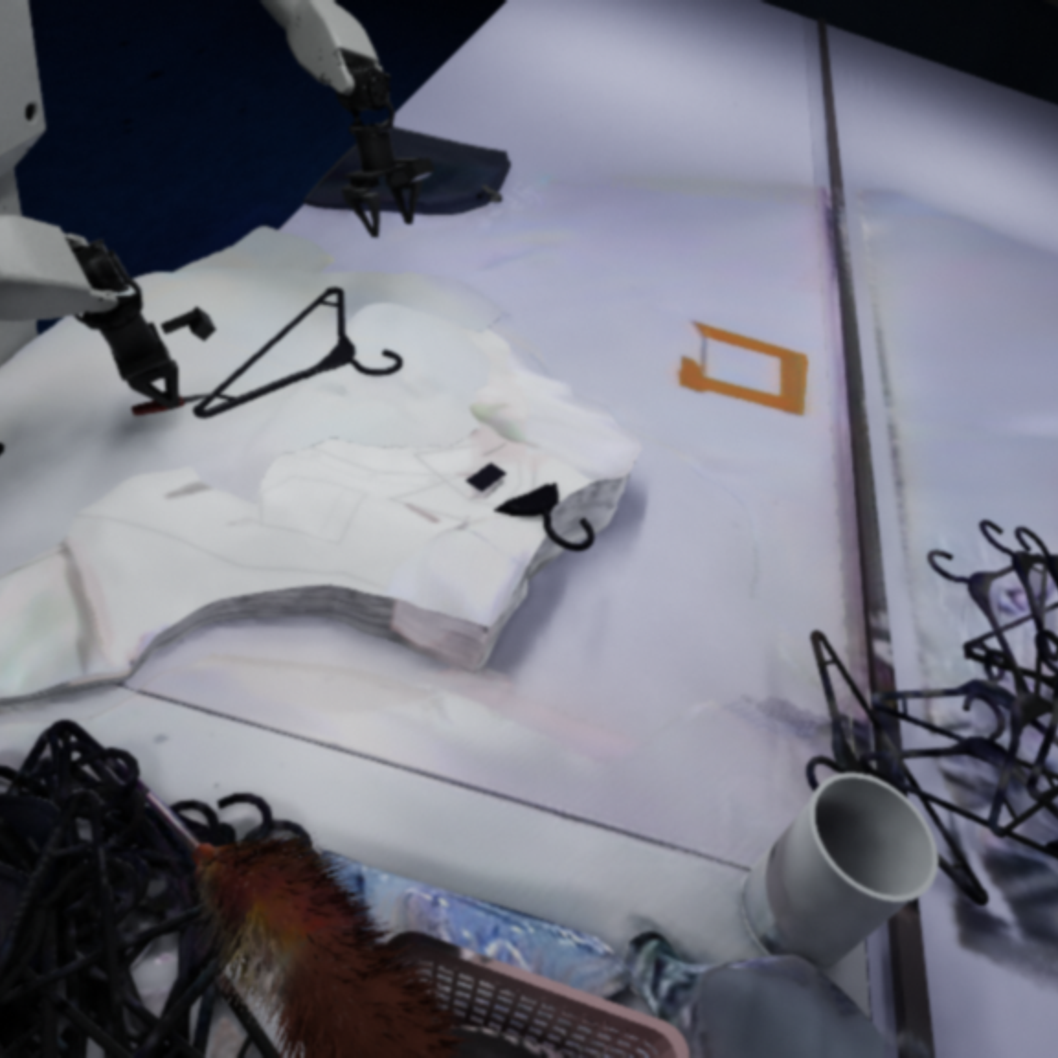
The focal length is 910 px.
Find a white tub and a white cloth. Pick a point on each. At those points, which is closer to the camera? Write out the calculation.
White tub: at (818, 900), depth: about 100.7 cm
White cloth: at (432, 546), depth: about 124.8 cm
Depths: 100.7 < 124.8
Answer: white tub
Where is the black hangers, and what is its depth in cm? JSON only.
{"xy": [32, 812], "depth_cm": 92.9}
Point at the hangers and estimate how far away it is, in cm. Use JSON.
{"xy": [1024, 715], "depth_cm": 142.4}
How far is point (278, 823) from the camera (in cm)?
104.7
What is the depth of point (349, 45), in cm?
143.9
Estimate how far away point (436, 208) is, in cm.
219.0
